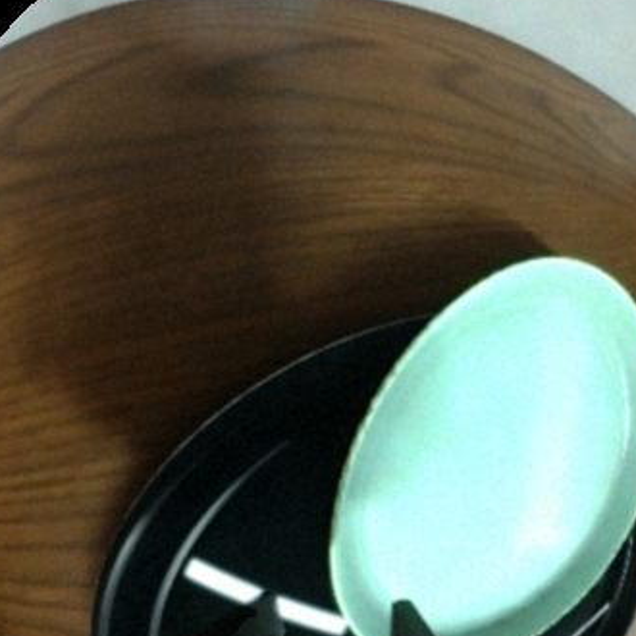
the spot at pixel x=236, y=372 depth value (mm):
117
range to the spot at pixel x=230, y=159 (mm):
131
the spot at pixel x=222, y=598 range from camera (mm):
96
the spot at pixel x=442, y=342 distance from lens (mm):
108
